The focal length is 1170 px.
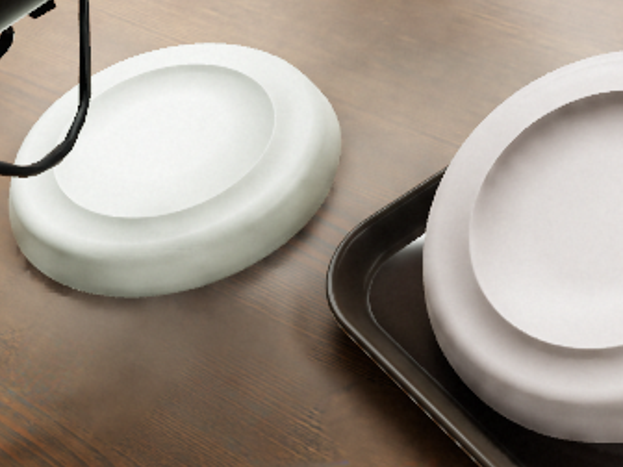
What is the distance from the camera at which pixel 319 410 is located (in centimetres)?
51.6

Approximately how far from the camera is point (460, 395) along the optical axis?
50.3 centimetres

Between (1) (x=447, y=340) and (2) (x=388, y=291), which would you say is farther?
(2) (x=388, y=291)

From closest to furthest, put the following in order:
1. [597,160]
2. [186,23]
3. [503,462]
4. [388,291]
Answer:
[503,462]
[597,160]
[388,291]
[186,23]

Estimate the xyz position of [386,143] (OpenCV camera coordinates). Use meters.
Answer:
(0.040, -0.048, 0.626)

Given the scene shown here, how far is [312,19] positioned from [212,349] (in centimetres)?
25.3

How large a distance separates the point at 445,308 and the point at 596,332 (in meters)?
0.069

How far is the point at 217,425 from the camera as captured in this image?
20.52 inches

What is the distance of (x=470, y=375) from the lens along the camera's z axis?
49.3 cm

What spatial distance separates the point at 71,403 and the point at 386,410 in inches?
5.76

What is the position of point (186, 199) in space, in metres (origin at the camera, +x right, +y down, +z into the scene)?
(-0.063, -0.017, 0.592)

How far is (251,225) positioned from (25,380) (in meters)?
0.128

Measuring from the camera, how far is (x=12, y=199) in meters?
0.624

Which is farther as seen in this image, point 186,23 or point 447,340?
point 186,23

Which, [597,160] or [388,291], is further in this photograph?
[388,291]

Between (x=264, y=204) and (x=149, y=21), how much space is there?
0.726ft

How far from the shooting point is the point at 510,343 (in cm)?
47.9

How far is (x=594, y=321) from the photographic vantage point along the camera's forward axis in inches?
18.30

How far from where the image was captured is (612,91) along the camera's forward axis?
0.506 meters

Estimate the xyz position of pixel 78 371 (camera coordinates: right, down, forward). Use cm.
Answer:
(-10.8, 6.4, 55.8)

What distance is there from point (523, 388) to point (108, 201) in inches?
9.59

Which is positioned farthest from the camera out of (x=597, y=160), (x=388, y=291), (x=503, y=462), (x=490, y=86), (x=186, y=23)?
(x=186, y=23)

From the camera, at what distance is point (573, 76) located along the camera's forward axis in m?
0.522
